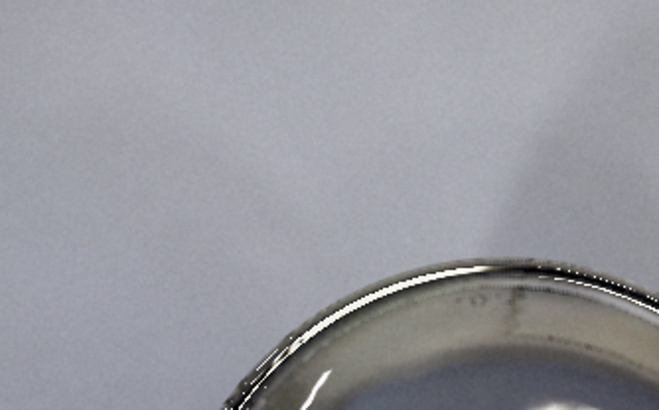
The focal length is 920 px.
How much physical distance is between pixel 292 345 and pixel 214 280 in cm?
16.0

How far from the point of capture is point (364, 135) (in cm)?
30.1

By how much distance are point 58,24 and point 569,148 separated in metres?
0.18

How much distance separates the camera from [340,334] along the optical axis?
0.13m

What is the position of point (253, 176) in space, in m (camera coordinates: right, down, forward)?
(-0.024, -0.009, 0.300)

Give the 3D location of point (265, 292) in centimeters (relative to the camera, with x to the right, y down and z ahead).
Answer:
(-2.0, 2.7, 28.5)

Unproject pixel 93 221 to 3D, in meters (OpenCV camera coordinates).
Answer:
(-0.075, 0.006, 0.300)

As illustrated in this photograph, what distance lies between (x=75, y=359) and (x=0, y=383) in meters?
0.02

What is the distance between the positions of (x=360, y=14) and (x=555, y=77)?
0.230ft

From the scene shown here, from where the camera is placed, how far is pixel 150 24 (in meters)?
0.33

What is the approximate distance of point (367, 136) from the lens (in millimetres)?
300

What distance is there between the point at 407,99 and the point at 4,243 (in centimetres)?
13.7

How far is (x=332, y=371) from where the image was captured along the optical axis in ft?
0.41

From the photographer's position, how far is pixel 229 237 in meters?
0.29

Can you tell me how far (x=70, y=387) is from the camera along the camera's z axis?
0.28 m

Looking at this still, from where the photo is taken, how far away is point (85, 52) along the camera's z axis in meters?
0.32

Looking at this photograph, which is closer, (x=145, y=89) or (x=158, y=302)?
(x=158, y=302)

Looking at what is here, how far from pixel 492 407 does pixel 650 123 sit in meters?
0.20

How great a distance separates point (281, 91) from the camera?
31.0 centimetres
